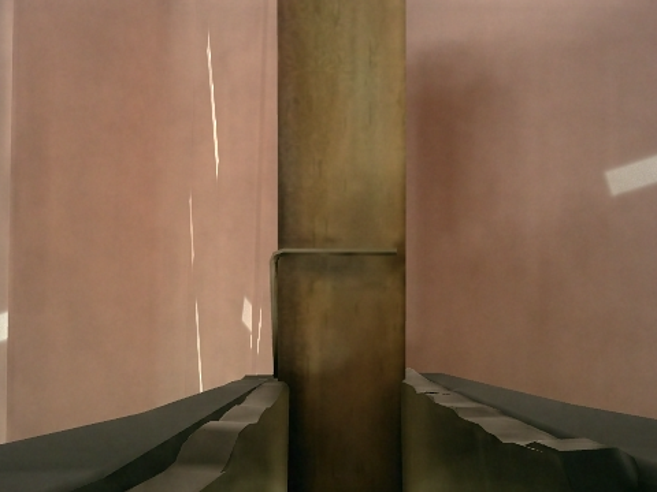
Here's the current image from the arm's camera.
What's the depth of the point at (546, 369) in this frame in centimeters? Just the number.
12.8

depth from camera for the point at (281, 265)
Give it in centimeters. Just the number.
7.4

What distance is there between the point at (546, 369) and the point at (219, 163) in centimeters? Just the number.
7.4

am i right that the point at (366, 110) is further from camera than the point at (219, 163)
no

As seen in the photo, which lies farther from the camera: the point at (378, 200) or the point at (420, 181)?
point at (420, 181)

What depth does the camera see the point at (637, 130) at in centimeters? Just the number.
12.2

